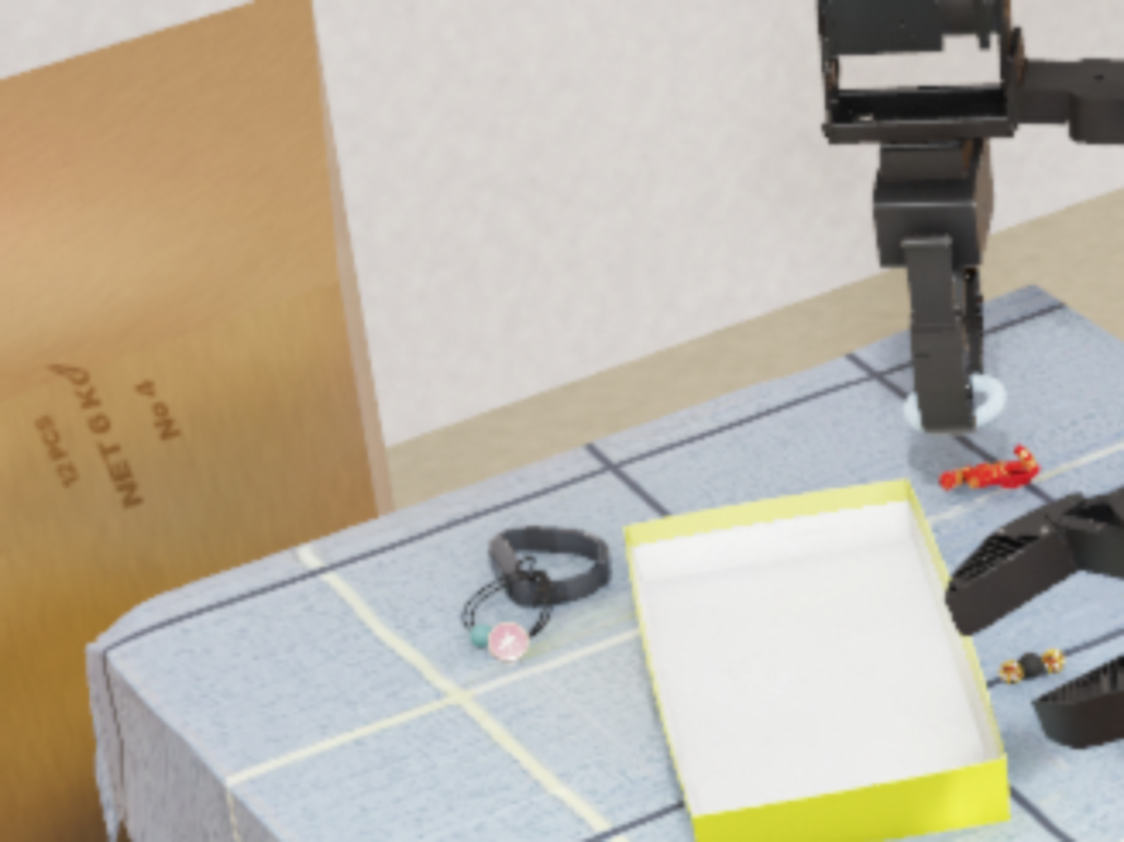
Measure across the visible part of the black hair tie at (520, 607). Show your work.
Real size ~ 5.3 cm
Opposite edges: (474, 643), (552, 584)
Size in pixels = sqrt((552 - 474)**2 + (643 - 584)**2) = 98 px
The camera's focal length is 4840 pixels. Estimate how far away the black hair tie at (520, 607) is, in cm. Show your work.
Depth = focal length * real size / size in pixels = 4840 * 5.3 / 98 = 261.8 cm
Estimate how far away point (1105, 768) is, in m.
2.368
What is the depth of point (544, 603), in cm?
252.4
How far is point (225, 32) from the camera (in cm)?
332.2
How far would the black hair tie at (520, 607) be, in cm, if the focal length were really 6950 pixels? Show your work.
Depth = focal length * real size / size in pixels = 6950 * 5.3 / 98 = 375.9 cm
